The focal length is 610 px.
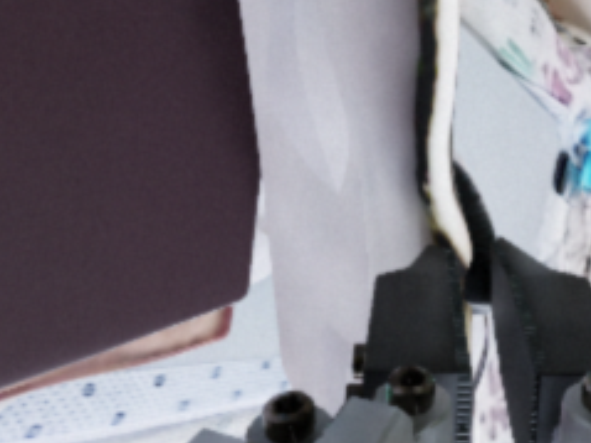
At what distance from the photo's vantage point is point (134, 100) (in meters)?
0.299

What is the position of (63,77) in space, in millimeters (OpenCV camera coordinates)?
(-93, -61, 277)

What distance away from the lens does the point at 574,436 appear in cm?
6.2

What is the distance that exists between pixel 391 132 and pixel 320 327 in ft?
0.291

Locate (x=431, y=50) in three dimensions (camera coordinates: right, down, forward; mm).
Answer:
(24, -29, 100)

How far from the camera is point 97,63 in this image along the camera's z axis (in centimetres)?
28.3

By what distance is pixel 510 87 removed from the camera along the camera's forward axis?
856 mm

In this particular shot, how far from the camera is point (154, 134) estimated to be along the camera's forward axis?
310mm

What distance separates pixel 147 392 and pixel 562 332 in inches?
17.37

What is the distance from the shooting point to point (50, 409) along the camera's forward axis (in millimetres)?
430

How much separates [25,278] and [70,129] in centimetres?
6.6

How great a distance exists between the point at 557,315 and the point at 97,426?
429 mm

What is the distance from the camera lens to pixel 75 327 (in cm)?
31.1

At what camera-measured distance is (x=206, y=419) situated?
1.765 ft

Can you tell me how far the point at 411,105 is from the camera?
0.350ft

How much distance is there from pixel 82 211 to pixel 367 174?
19.9cm

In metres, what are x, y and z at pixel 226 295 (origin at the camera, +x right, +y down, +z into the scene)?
(-0.035, 0.042, 0.368)

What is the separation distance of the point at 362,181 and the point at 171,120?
0.655 ft
